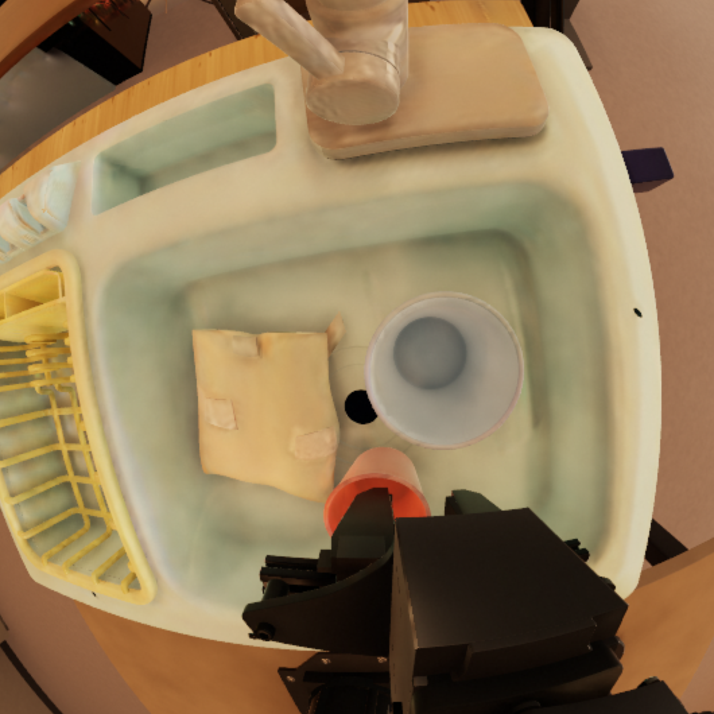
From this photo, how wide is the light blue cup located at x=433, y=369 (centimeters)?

approx. 5.0 centimetres

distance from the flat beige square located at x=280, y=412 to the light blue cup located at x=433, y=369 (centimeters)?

approx. 7.5 centimetres

